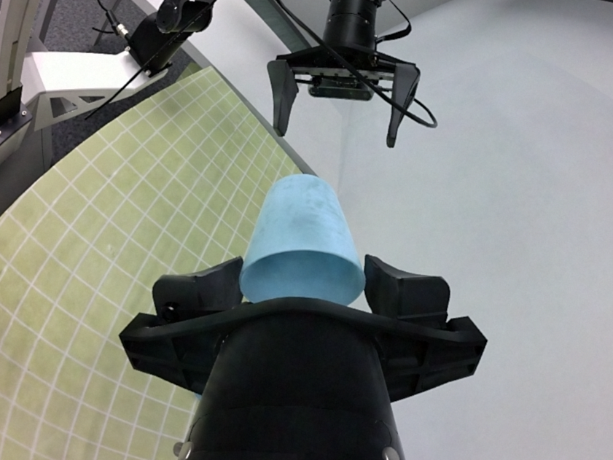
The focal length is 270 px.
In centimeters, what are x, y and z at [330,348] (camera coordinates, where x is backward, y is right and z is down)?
(-6.4, 0.6, 3.0)

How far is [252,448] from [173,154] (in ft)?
1.623

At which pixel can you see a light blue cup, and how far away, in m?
(310, 213), 0.156 m

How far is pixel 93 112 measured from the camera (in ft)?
1.170

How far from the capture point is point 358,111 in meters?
1.389

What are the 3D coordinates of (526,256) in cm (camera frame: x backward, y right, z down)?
(-38.0, 40.3, 5.3)

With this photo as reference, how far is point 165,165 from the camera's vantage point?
41.6cm

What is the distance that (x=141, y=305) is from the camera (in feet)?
1.047

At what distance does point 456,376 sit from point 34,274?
40.5 centimetres

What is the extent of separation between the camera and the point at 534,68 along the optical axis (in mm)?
644

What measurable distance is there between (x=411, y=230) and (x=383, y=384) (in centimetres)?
60.3

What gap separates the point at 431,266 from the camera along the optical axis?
518 millimetres

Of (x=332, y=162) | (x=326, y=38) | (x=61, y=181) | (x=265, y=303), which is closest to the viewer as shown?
(x=265, y=303)

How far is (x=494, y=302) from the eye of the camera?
0.379 m

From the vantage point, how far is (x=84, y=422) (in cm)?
18.9

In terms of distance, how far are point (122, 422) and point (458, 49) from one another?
1968mm

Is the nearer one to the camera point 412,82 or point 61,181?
point 412,82

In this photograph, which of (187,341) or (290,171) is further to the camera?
(290,171)
